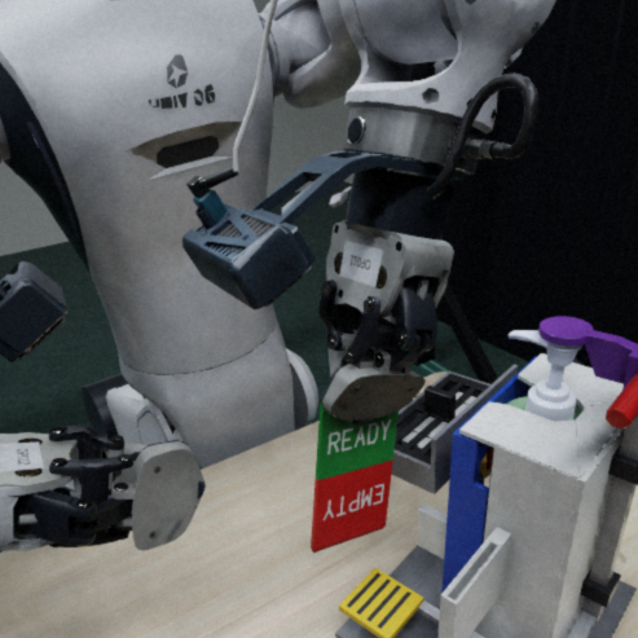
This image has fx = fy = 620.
Operator: Would you say the dark grey slotted tray at column 443, row 408 is behind the white box-shaped stand at column 551, row 500, depth-wise, from the camera's view? True or false?
Robot: True
Operator: In the actual world, the white box-shaped stand at column 551, row 500 is how far from the sign at column 343, row 469? Roughly is fine.
Robot: ~15 centimeters
Operator: For this image, determine the depth of the pin at column 617, row 418. Roughly is fine.
Robot: ~37 centimeters
Operator: The pin at column 617, row 418 to the dark grey slotted tray at column 443, row 408, how far? Roughly is fine.
Robot: ~18 centimeters
Operator: I want to know how far the spot at pixel column 1, row 583 is from the camera. Roughly is fine.
Robot: ~62 centimeters
Operator: Give me the range from the camera to the sign at column 343, row 469. Roughly is fine.
Robot: ~39 centimeters
